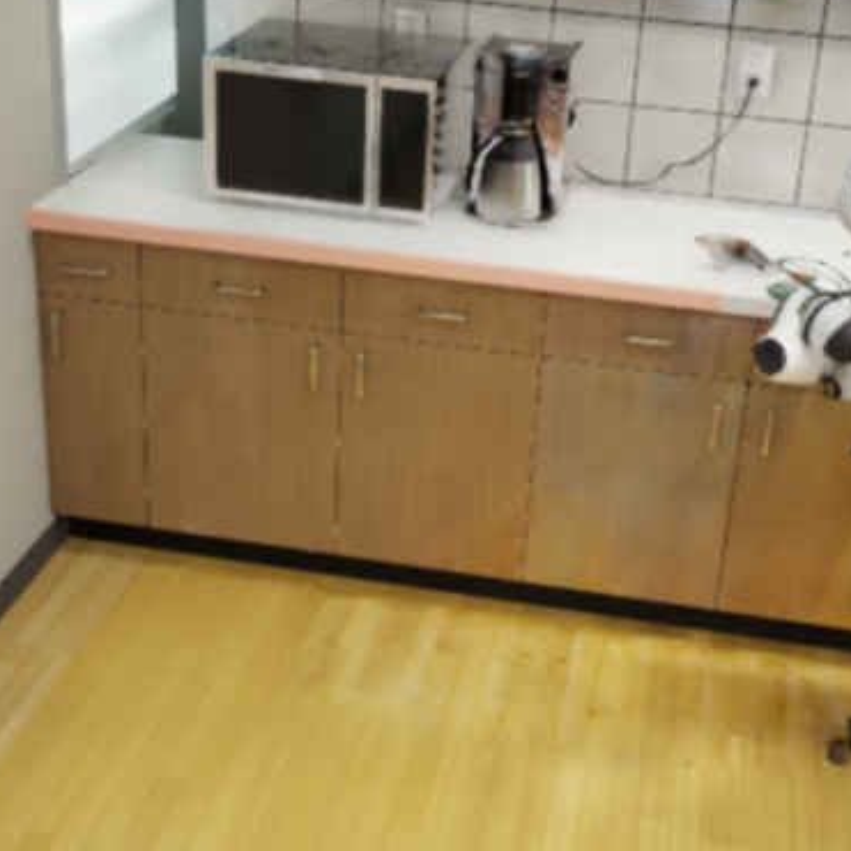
Edge to edge, the wooden cabinet door seen at (635, 516) spans 1.4 feet.
The distance from the camera to the wooden cabinet door seen at (635, 516) is 10.7 feet.
The real width of the microwave seen at (339, 136) is roughly 2.0 feet.
Looking through the camera, the microwave seen at (339, 136) is about 10.5 feet away.
